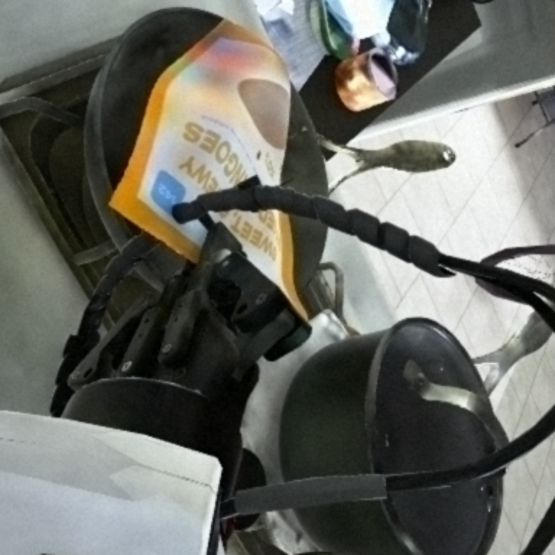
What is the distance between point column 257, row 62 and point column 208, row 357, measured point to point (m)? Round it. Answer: Approx. 0.22 metres.
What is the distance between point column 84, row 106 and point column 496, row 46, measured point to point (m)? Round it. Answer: Approx. 1.38 metres.
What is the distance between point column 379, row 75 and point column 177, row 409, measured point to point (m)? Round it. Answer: Approx. 0.90 metres.
